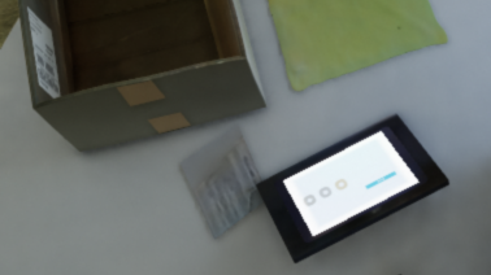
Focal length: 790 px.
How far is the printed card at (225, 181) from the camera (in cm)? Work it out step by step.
Physical size: about 15.7 cm
Opposite edges: (209, 144), (242, 219)
Apparent size = sqrt((242 - 209)^2 + (219 - 144)^2) = 82 px
Distance = focal length * physical size / apparent size = 790 * 15.7 / 82 = 151.3 cm
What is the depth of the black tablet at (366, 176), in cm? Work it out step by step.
Physical size: about 29.3 cm
Opposite edges: (274, 224), (423, 147)
Apparent size = sqrt((423 - 274)^2 + (224 - 147)^2) = 168 px
Distance = focal length * physical size / apparent size = 790 * 29.3 / 168 = 137.8 cm
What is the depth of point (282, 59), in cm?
155.4
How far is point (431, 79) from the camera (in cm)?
152.4
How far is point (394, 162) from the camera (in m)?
1.390
